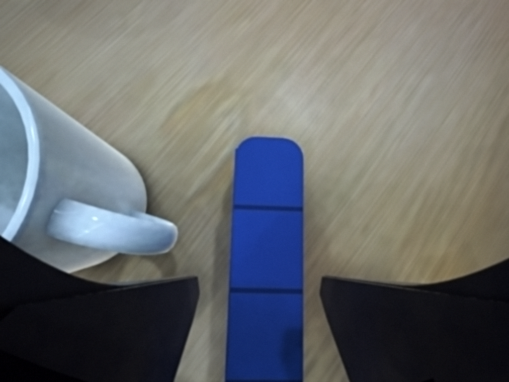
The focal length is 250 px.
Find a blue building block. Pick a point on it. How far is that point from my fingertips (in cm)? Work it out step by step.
Where the fingertips would meet: at (259, 284), depth ≈ 11.7 cm
Blue building block: at (261, 322), depth ≈ 9.2 cm
Ahead = object depth - fingertip depth = 9.2 - 11.7 = -2.5 cm
Right of the fingertips ≈ 0.0 cm
Down from the fingertips ≈ 0.5 cm
Straight-line distance = √(ahead² + right² + down²) = √((-2.5)² + 0.0² + 0.5²) = 2.5 cm
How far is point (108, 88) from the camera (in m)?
0.16
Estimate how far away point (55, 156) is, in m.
0.07
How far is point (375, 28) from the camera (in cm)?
18.2
